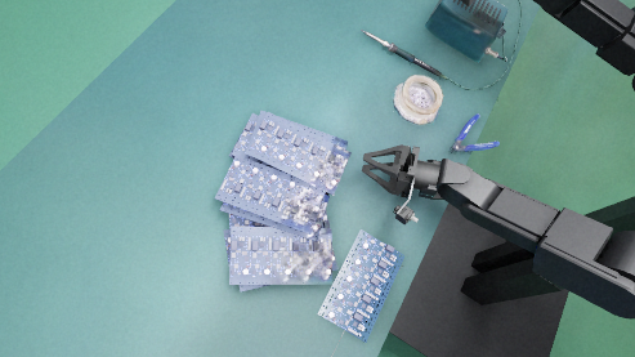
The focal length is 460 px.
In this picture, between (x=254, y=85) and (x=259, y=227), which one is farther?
(x=254, y=85)

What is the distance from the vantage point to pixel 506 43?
1.201 metres

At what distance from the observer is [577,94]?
7.274 ft

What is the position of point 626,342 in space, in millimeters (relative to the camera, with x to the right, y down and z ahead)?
(1217, 644, 1793)

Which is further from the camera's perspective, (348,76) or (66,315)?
(348,76)

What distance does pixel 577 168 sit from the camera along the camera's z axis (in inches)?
80.76

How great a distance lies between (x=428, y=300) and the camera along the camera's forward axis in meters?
1.391

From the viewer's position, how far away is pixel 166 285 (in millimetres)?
790

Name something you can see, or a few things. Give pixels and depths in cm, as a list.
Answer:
- beige round container (410, 107): 100.4 cm
- soldering iron (402, 54): 108.4 cm
- blue circuit board (367, 285): 87.2 cm

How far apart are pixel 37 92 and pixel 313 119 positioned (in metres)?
1.158

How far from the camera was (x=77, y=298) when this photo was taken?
75.1 cm

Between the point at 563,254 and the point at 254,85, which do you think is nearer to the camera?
the point at 563,254

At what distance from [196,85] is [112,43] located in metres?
0.997

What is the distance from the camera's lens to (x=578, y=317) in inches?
70.13

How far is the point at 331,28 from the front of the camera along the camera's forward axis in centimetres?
107.9

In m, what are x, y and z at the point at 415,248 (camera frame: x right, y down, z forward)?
(0.199, 0.142, 0.928)

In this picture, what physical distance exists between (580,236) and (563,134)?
5.196 feet

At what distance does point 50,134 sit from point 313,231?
51.5cm
